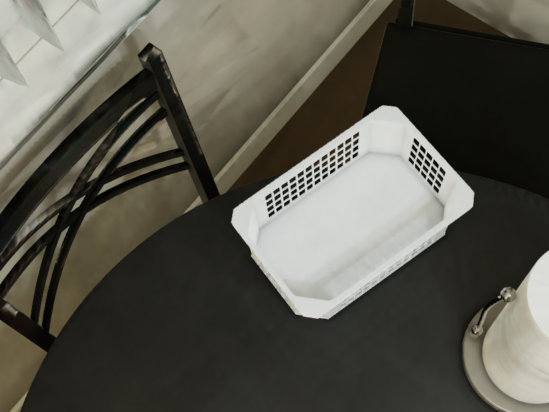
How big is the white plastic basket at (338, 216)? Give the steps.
True size ~ 29.3 cm
Opposite edges: (265, 275), (437, 151)
Apparent size = sqrt((437 - 265)**2 + (275 - 151)**2) = 212 px
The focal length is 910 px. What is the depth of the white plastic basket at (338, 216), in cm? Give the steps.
Depth = focal length * true size / apparent size = 910 * 29.3 / 212 = 125.8 cm
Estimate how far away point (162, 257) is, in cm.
134.9
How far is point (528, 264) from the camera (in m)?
1.285
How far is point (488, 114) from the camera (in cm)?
170.5
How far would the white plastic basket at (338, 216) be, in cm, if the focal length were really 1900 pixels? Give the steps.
Depth = focal length * true size / apparent size = 1900 * 29.3 / 212 = 262.6 cm
